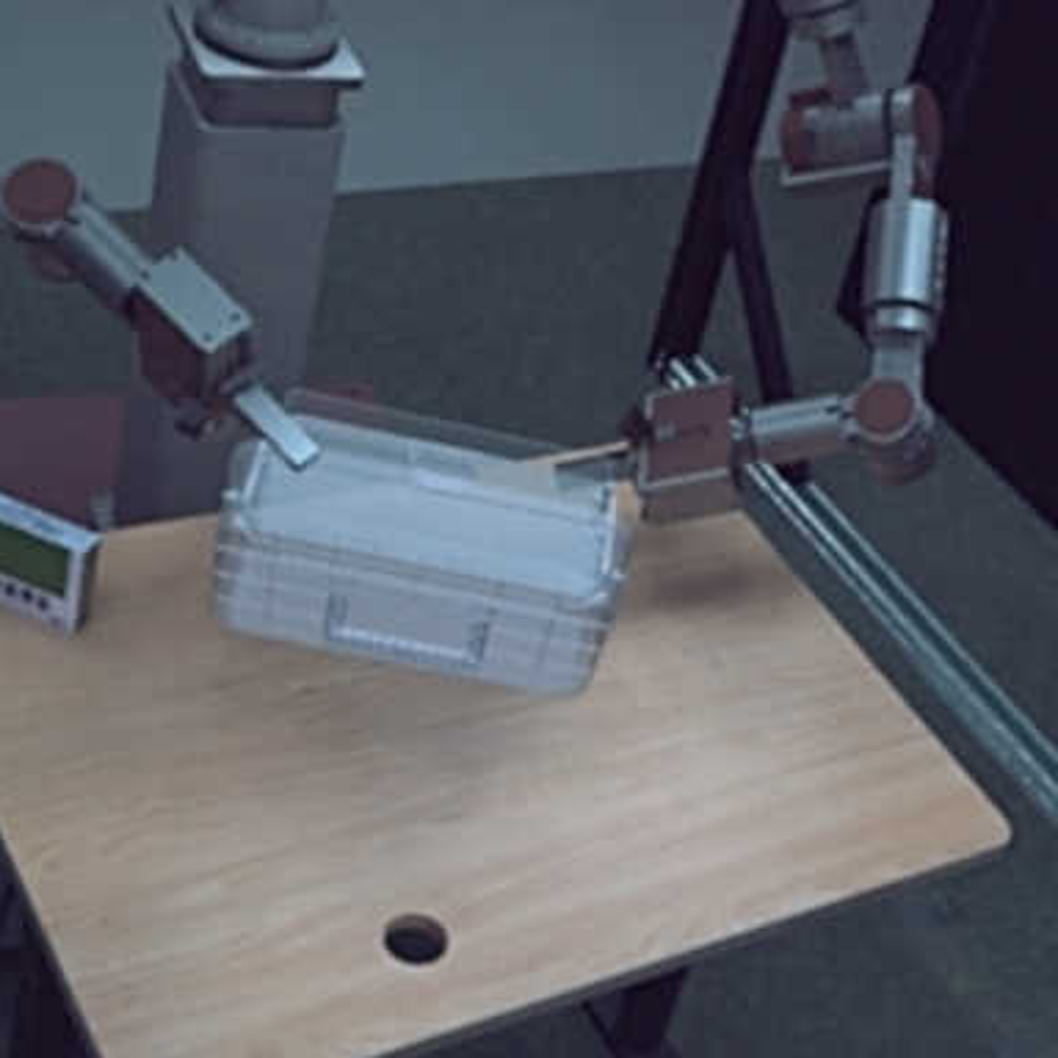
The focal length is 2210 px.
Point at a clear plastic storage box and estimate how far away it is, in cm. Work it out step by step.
Pixel: (366, 512)
Edge pixels: (224, 502), (623, 582)
Size in pixels = √((623 - 224)² + (582 - 502)²) = 407 px
Real size ≈ 30.6 cm
Depth = focal length · real size / size in pixels = 2210 · 30.6 / 407 = 166.2 cm
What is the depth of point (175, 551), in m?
1.954
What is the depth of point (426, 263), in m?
3.618
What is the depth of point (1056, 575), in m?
3.344
